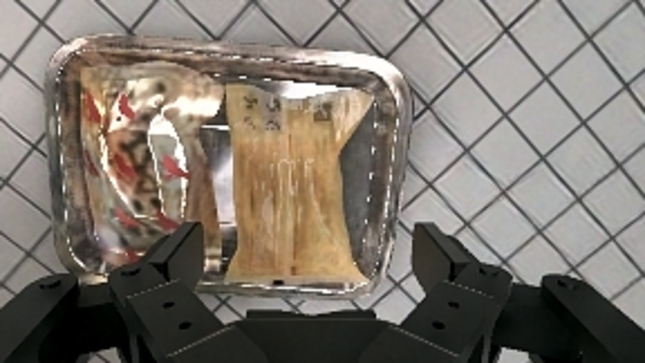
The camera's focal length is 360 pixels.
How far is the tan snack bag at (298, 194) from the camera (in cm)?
27.5
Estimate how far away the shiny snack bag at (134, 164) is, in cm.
25.5
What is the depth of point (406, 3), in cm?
25.2
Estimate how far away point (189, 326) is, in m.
0.07
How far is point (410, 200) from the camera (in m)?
0.28
